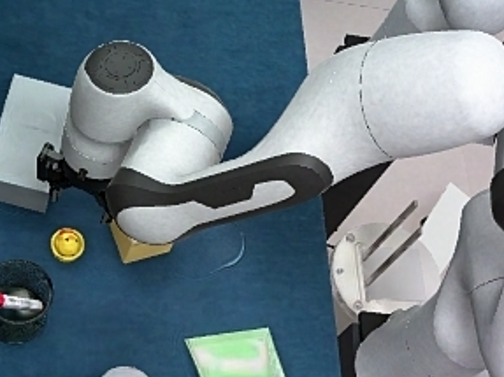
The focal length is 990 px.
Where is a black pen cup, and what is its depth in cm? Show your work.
Location: (18, 330)
Edges: (19, 259), (19, 343)
Size in pixels = 343 - 259 = 84 px
True size ≈ 11.5 cm
Distance from the camera = focal length · true size / size in pixels = 990 · 11.5 / 84 = 135.5 cm
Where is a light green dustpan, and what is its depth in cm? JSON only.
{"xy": [250, 376], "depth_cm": 139.2}
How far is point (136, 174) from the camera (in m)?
1.008
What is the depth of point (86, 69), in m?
1.024
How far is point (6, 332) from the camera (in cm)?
131.1
